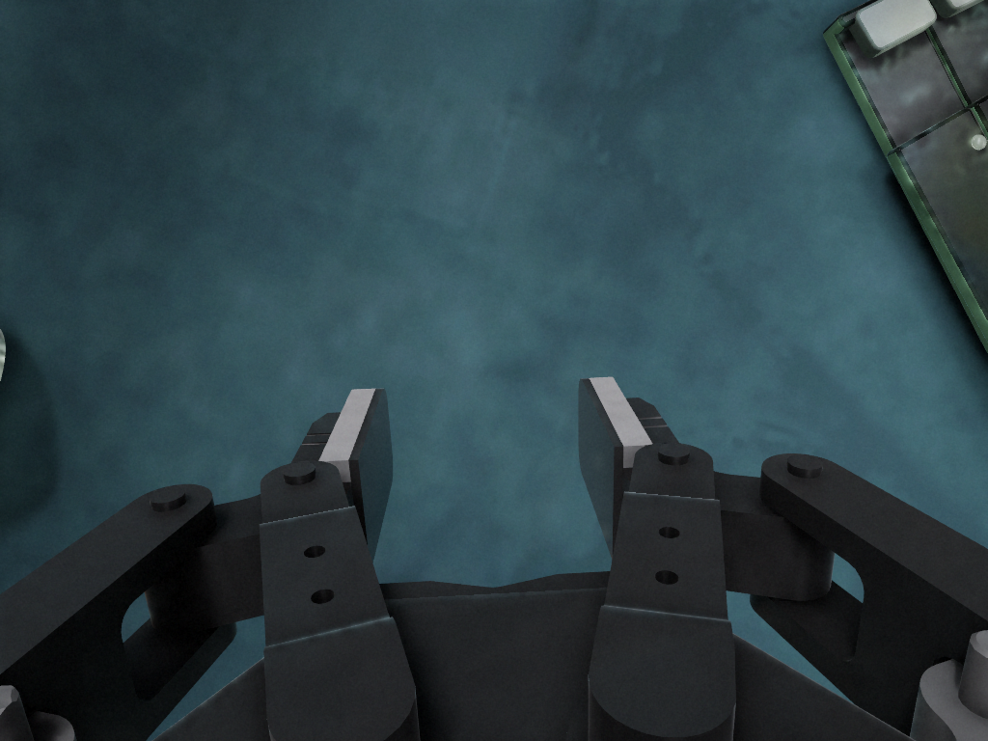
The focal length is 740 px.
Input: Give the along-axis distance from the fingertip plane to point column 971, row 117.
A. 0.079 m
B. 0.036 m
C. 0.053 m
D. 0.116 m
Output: D. 0.116 m
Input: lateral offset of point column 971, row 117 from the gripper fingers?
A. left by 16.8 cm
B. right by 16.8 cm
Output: B. right by 16.8 cm
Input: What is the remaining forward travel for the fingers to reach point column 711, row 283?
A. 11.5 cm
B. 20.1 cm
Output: A. 11.5 cm
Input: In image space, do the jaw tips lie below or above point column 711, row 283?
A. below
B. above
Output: A. below
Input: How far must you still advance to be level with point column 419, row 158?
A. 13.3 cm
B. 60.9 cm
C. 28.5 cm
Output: A. 13.3 cm
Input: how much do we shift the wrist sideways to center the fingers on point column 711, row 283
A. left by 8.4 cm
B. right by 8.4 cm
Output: B. right by 8.4 cm
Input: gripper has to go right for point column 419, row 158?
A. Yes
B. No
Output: B. No
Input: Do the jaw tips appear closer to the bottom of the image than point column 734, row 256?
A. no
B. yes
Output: B. yes
